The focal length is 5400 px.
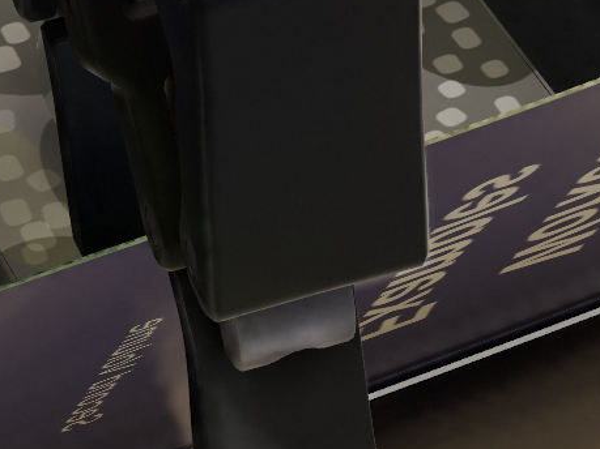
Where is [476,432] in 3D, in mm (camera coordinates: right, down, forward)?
(29, 35, 897)

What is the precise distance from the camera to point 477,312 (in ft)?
2.90

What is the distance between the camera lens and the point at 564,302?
0.91 metres

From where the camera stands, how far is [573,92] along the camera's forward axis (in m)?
0.73

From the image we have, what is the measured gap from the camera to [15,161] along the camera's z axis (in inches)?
40.11

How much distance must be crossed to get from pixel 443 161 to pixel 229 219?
0.12 metres

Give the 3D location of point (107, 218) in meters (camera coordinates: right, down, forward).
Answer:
(-0.026, -0.001, 0.729)

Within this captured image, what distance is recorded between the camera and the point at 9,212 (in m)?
1.01

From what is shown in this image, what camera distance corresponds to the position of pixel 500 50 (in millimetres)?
1034

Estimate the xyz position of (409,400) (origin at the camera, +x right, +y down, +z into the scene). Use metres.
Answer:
(0.018, 0.029, 0.905)

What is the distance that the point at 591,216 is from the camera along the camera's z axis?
0.84 m

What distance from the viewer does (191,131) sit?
24.48 inches

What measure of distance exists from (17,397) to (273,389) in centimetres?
11.9

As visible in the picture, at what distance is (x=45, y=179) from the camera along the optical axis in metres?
1.01
